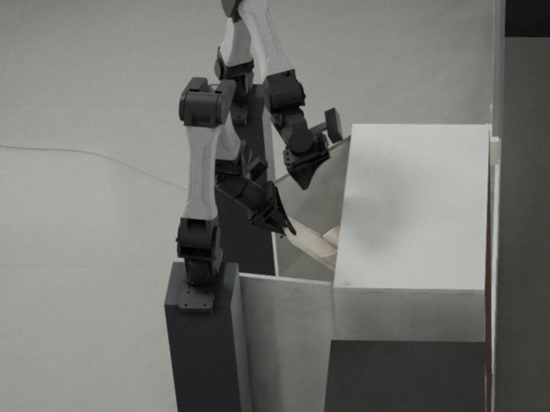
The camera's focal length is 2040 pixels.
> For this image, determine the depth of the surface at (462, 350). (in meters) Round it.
4.1 m
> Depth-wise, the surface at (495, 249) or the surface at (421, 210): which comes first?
The surface at (421, 210)
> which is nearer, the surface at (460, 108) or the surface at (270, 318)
The surface at (270, 318)
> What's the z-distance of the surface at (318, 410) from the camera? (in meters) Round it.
4.6 m
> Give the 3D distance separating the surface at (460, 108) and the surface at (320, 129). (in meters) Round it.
1.9 m
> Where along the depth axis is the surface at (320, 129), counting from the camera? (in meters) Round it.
4.4 m
